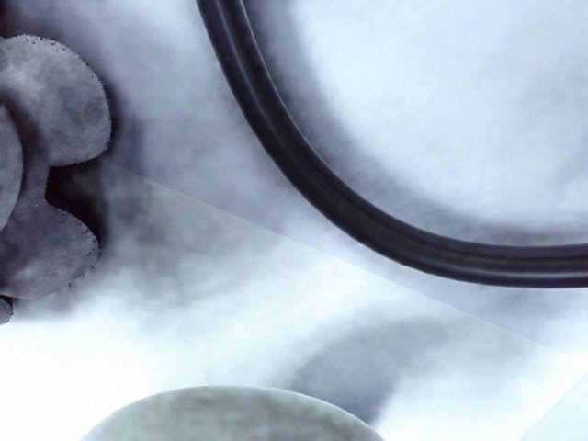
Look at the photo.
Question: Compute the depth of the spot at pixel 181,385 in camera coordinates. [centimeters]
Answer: That's 12.3 cm.

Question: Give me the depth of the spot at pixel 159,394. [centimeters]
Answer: Somewhere near 7.6 cm.

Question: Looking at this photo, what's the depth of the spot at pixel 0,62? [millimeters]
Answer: It's 77 mm away.

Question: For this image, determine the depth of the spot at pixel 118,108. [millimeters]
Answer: Roughly 97 mm.

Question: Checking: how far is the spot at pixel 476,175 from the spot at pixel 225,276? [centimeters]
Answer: The distance is about 5.3 cm.

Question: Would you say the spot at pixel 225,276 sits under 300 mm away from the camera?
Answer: yes

